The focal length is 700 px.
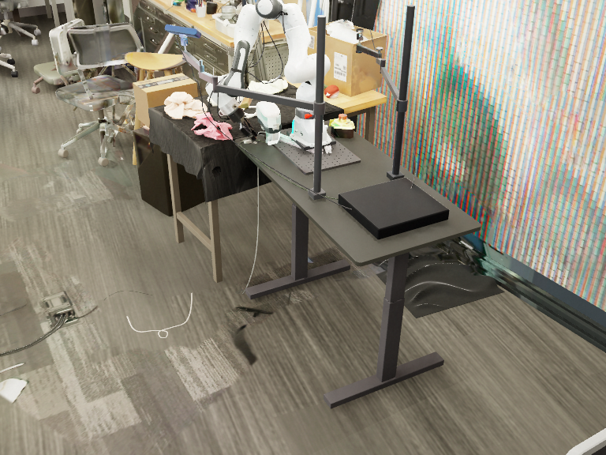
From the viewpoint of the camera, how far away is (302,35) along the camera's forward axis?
3.216 m

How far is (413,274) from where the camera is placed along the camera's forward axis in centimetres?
404.2

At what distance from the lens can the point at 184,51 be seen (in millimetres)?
3216

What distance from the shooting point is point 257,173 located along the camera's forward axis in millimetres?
3703

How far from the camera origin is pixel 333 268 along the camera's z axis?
159.18 inches

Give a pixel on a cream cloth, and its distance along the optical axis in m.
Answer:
(184,104), 3.866 m

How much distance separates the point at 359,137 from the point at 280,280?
3.072 ft

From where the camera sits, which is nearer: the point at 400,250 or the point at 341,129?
the point at 400,250

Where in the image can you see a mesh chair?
[109, 47]

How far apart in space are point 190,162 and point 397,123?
3.767 ft

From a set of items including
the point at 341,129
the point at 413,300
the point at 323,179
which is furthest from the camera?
the point at 413,300

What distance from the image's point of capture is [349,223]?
9.432 ft

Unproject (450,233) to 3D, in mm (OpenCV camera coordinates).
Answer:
(595, 24, 2822)

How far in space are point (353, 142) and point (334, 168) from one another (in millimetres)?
301

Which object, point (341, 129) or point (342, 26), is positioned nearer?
point (341, 129)

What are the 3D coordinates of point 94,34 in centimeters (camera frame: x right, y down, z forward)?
(-143.2, -132.4, 481.9)

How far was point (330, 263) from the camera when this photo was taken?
4089 millimetres

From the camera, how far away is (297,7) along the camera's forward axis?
3.211 m

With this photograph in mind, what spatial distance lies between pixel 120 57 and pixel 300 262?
2176mm
